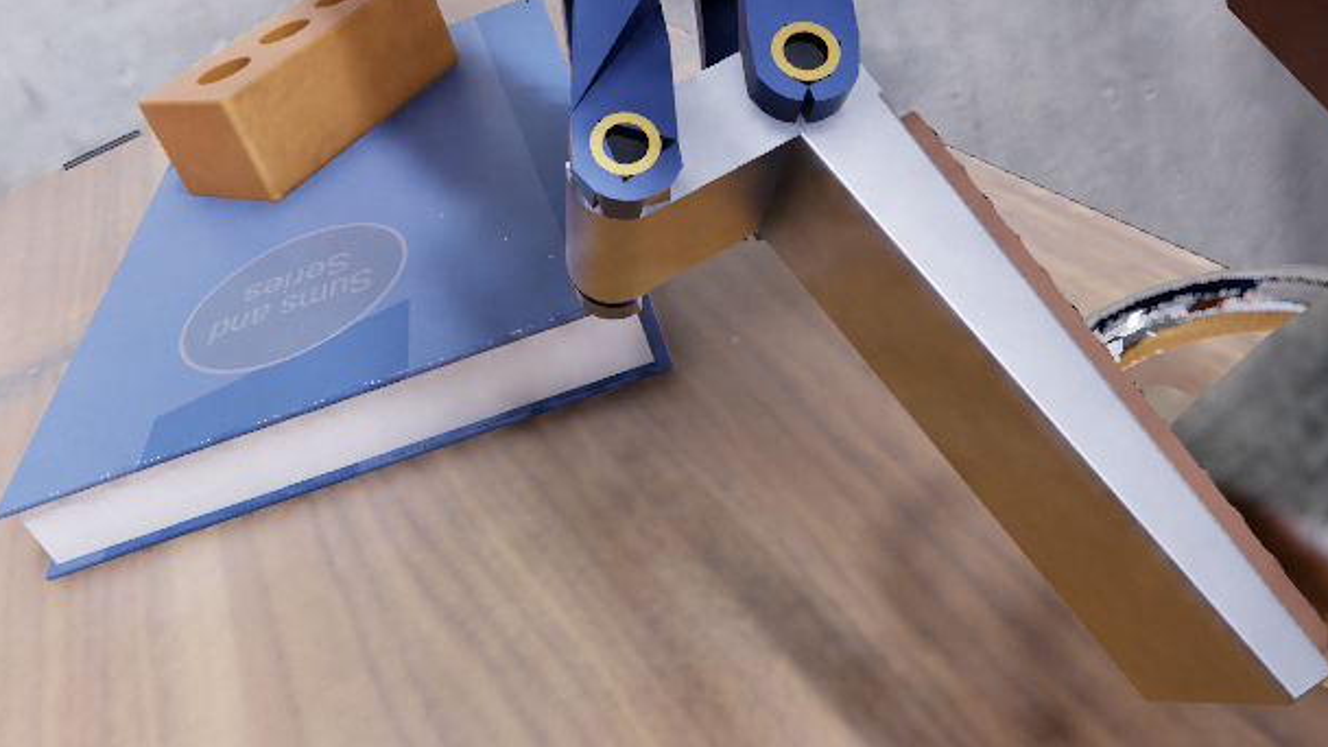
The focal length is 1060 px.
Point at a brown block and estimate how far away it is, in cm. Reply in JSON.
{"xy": [228, 119], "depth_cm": 33.0}
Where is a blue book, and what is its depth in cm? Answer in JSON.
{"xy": [313, 317], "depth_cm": 27.4}
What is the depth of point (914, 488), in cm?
19.5
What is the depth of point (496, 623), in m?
0.201
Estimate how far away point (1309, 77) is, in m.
0.118
